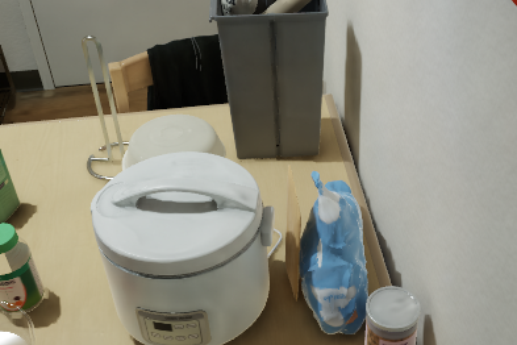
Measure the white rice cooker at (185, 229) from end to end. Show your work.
Real size: about 32.8 cm
Edges: (164, 154), (219, 344)
Size in pixels = sqrt((219 - 164)^2 + (344 - 154)^2) = 198 px
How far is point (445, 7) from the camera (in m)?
0.889
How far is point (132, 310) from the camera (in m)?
1.100
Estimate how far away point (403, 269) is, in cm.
127.5
